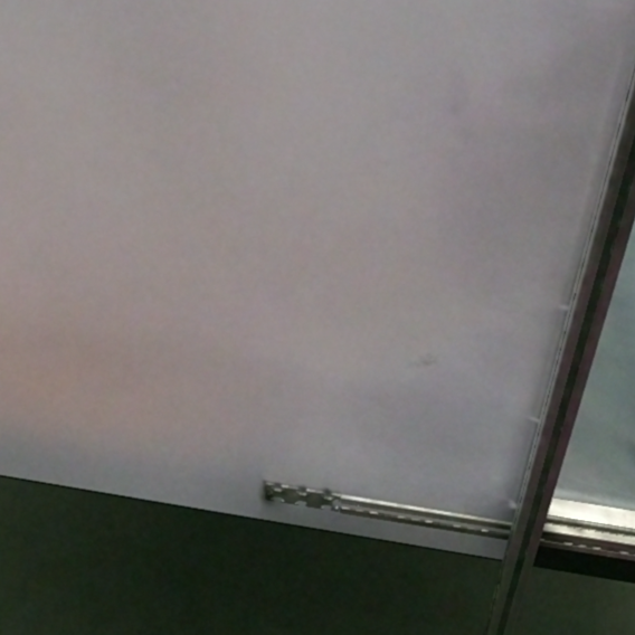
> Estimate the distance from the camera to the spot at pixel (472, 522). Answer in a sentence.
The distance between the lens and the spot at pixel (472, 522) is 122.6 centimetres.
> Which would the camera see as farther away: the spot at pixel (101, 63) or the spot at pixel (365, 480)? Answer in a sentence.
Of the spot at pixel (101, 63) and the spot at pixel (365, 480), the more remote from the camera is the spot at pixel (365, 480).
> What is the distance between the camera and the spot at pixel (325, 126)? Answer in a sentence.
The distance from the camera to the spot at pixel (325, 126) is 91.0 centimetres.
> What's the range from the camera to the spot at pixel (3, 28)? Answer in a sentence.
The distance between the camera and the spot at pixel (3, 28) comes out to 89.9 centimetres.
> Depth of the spot at pixel (283, 426) from the viewer? Answer in a sentence.
From the viewpoint of this photo, the spot at pixel (283, 426) is 117.8 centimetres away.
> How far from the camera would you say the spot at pixel (448, 352) is? Answer in a sentence.
Along the camera's viewing axis, the spot at pixel (448, 352) is 106.1 centimetres out.
> So how far is the spot at pixel (283, 426) from the spot at pixel (101, 63)? Answer in a sentence.
Between the spot at pixel (283, 426) and the spot at pixel (101, 63), the distance is 46.2 centimetres.
